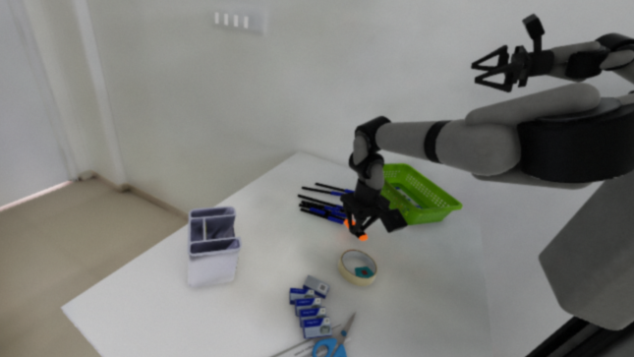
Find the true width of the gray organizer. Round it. 4 inches
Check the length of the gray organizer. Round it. 6 inches
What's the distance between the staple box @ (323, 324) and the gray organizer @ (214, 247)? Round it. 10 inches
